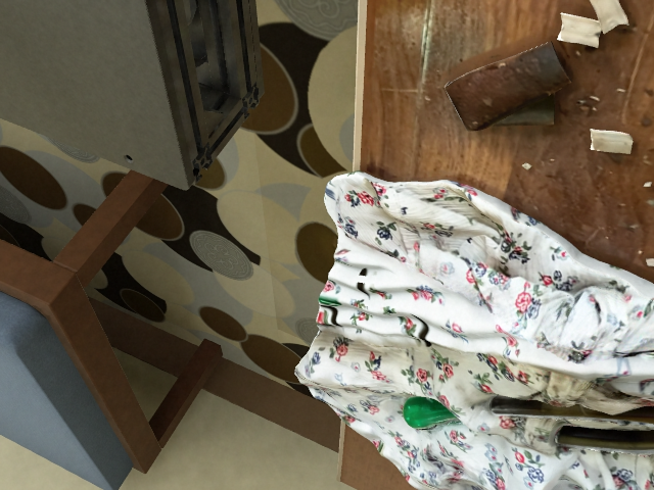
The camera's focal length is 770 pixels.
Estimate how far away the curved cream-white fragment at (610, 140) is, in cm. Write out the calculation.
Real size ≈ 1.8 cm
Opposite edges: (591, 139), (632, 143)
Size in pixels = √((632 - 591)² + (143 - 139)²) = 41 px
Depth = focal length · real size / size in pixels = 770 · 1.8 / 41 = 33.8 cm
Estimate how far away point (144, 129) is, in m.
0.619
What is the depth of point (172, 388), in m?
1.913
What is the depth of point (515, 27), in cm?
32.9
